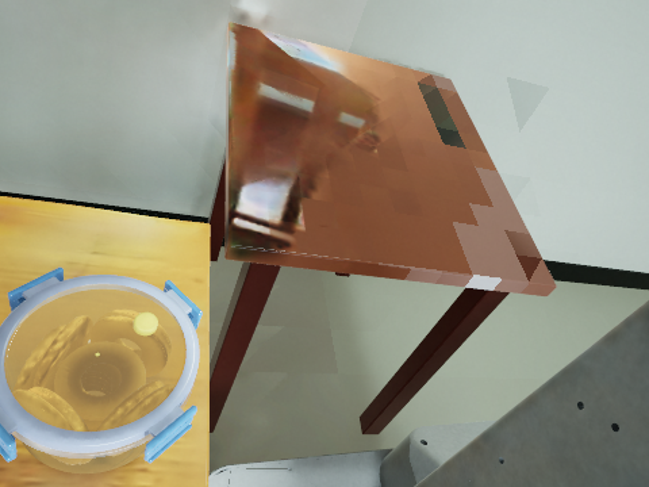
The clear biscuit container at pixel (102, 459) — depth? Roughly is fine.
12in.

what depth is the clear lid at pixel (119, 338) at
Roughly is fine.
13in.

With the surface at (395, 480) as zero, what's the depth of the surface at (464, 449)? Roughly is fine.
-16in.

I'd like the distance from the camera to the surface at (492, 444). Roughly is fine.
13in.

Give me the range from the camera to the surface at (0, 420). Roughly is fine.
11in.

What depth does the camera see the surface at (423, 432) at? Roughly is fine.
30in.

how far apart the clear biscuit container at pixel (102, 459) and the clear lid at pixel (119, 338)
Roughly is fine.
3in.

